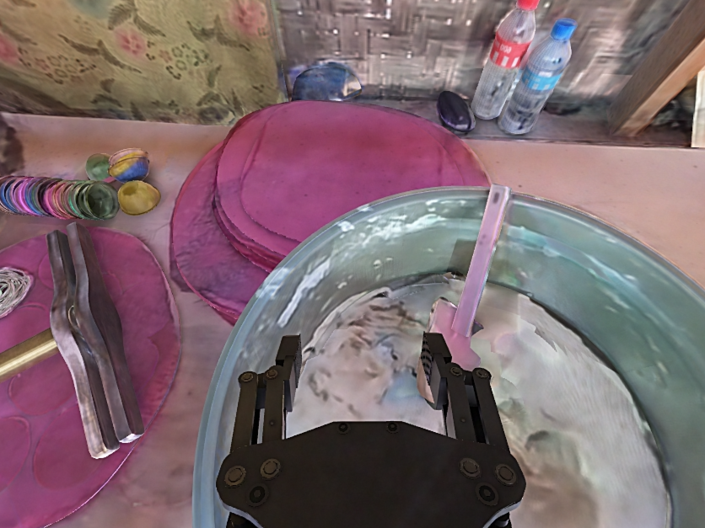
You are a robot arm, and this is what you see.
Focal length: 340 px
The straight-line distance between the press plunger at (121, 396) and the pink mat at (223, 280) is 6.7 inches.
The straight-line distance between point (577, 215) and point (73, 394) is 23.3 inches.
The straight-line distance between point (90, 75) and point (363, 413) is 29.6 inches.
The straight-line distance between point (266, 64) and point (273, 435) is 26.2 inches.
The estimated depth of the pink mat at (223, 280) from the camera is 19.0 inches.
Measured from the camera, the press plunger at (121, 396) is 15.1 inches away.
